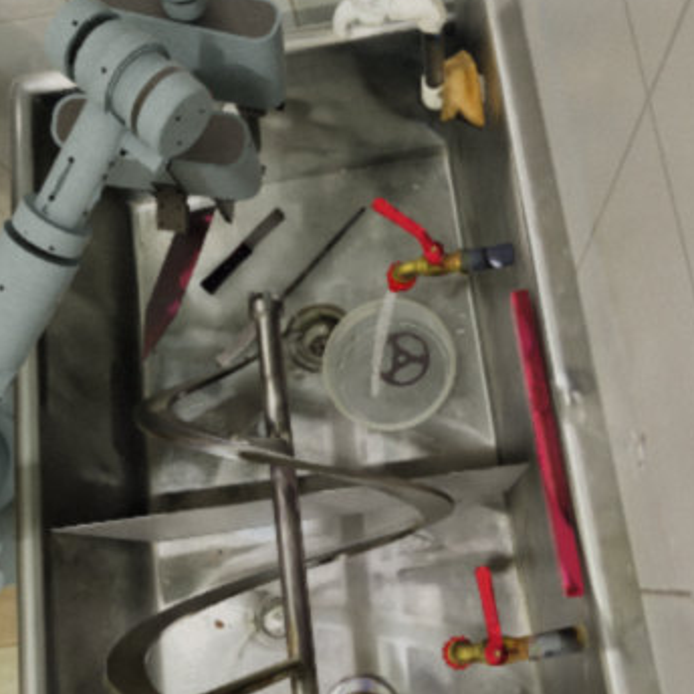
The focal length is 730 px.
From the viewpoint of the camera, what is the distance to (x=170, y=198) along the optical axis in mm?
697

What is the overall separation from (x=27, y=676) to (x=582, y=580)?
66.1 centimetres

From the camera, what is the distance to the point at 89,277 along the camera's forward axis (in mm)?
1205

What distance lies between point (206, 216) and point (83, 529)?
0.46m

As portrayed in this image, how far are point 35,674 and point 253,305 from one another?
1.696 ft

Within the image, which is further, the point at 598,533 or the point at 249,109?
the point at 249,109

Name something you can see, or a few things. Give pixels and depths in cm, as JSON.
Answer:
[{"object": "round translucent plastic container", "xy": [341, 354], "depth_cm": 129.2}, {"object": "grey metal strip", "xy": [261, 511], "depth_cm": 102.0}, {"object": "pinkish-red bar", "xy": [523, 317], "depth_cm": 72.9}, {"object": "white handled knife", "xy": [174, 269], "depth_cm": 77.6}]

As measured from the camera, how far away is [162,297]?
0.77m

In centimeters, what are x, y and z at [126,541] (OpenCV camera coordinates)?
(-33.8, 30.2, 113.8)

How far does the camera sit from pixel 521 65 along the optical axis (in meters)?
0.80

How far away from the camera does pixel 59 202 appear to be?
1.671 feet

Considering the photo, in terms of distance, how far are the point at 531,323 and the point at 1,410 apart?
4.086ft

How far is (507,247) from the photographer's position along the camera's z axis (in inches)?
31.48

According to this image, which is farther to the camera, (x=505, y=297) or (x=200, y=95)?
(x=505, y=297)

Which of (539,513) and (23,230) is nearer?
(23,230)

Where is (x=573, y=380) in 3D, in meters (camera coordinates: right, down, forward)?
(0.217, 0.031, 0.685)

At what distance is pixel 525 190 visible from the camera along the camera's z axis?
75.4 cm

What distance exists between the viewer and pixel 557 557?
2.210ft
